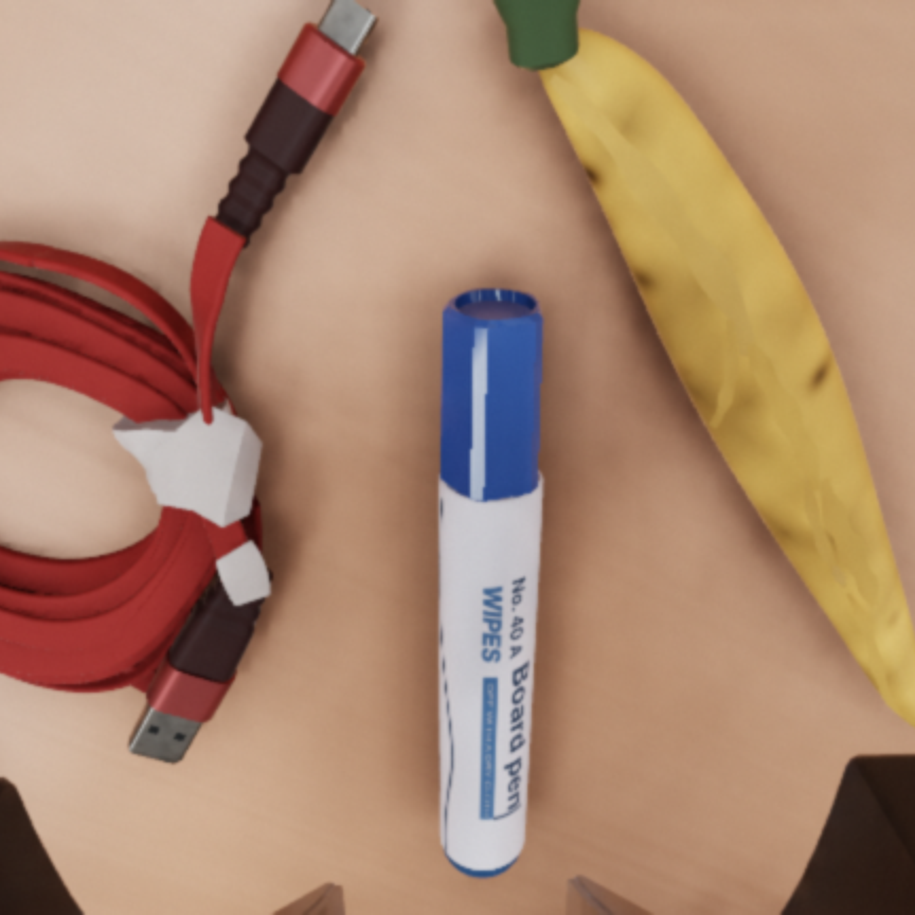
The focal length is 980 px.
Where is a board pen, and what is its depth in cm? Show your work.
Position in the image: (481, 786)
Endpoints: (438, 674), (533, 674)
Apparent size = 533 − 438 = 95 px
Actual size ≈ 1.8 cm
Distance = focal length × actual size / apparent size = 980 × 1.8 / 95 = 18.6 cm
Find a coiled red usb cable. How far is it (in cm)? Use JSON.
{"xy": [34, 600], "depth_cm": 18.3}
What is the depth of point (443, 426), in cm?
16.1
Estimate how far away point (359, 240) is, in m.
0.158
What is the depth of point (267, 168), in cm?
14.3
